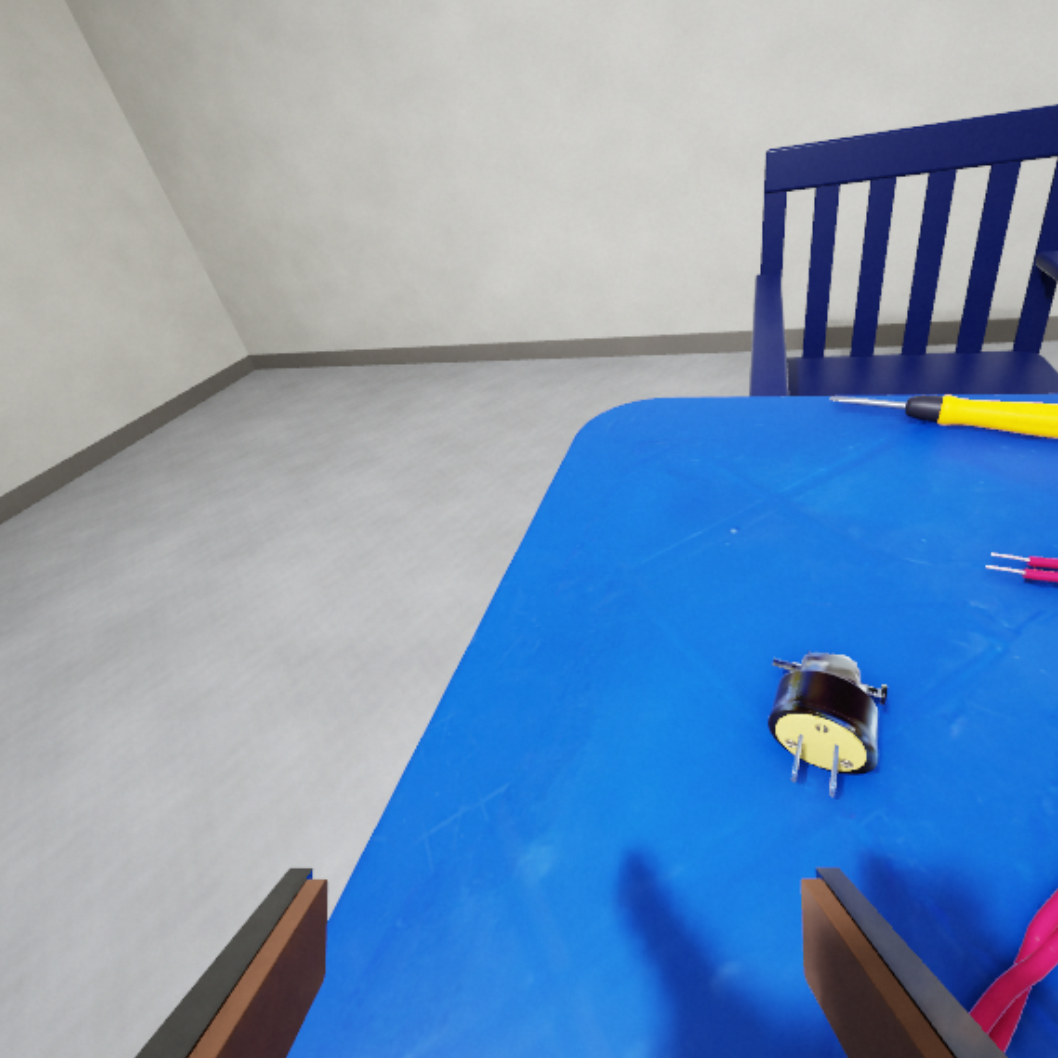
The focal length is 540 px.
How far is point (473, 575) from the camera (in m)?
1.431
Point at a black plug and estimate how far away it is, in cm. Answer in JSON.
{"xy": [822, 688], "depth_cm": 20.4}
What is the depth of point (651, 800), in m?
0.215
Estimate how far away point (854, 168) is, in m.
1.024
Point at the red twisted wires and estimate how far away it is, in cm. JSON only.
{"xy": [1057, 925], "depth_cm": 16.3}
